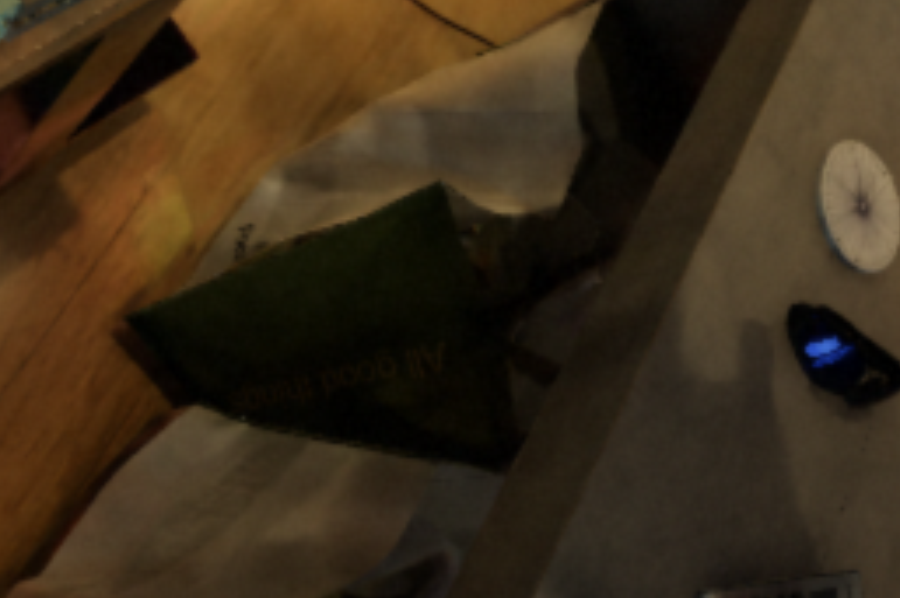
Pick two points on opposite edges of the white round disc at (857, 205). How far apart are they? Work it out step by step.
Real size: about 10.4 cm
Edges: (857, 144), (857, 271)
Size in the image = 271 - 144 = 127 px
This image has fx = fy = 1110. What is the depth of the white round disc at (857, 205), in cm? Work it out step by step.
Depth = focal length * real size / size in the image = 1110 * 10.4 / 127 = 90.9 cm
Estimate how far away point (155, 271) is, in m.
1.375
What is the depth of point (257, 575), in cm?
101.5
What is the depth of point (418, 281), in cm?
110.6
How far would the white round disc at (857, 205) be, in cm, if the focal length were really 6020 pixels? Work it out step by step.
Depth = focal length * real size / size in the image = 6020 * 10.4 / 127 = 493.0 cm
